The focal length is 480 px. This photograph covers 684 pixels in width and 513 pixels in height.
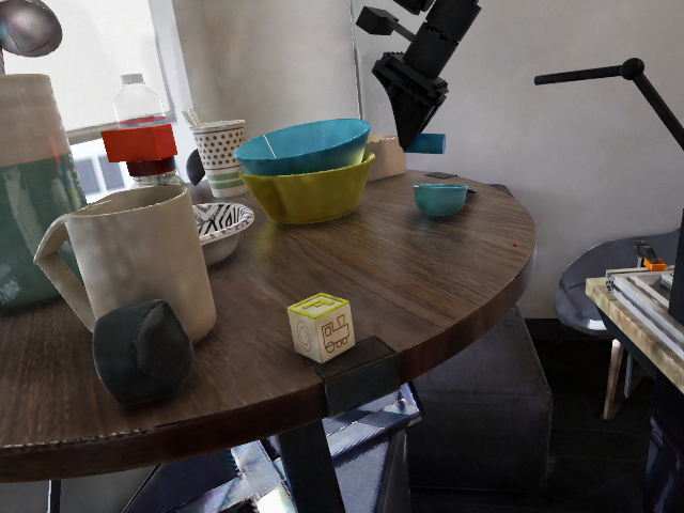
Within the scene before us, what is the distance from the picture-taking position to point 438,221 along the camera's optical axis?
54.1 centimetres

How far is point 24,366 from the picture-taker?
331mm

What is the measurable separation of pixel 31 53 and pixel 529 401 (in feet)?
4.20

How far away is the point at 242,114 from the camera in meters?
2.01

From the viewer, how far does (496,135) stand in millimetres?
1844

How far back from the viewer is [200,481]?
0.77 metres

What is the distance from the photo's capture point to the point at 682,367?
652 millimetres

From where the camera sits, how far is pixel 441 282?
38.8 cm

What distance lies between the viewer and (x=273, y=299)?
0.39 m

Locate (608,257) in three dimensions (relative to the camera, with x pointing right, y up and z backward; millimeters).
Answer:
(1044, -2, -1871)

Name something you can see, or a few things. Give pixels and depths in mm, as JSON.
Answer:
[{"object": "teal scooper", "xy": [436, 203], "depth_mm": 528}, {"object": "small toy cube", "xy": [314, 322], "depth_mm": 281}, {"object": "beige mug", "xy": [120, 249], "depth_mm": 287}, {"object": "blue cylinder block", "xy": [438, 141], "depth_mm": 689}, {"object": "yellow green bowl", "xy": [330, 192], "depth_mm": 553}, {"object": "red block", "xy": [151, 142], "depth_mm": 428}]

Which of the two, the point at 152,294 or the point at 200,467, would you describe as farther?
the point at 200,467

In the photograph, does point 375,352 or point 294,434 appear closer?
point 375,352

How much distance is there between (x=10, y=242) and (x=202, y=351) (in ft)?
0.71

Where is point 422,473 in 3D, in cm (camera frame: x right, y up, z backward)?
(23.7, -63.7, -140.0)

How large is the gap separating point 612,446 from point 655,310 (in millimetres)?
1024

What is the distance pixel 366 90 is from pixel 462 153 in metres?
0.45

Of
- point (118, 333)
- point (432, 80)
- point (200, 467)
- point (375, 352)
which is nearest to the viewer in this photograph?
point (118, 333)
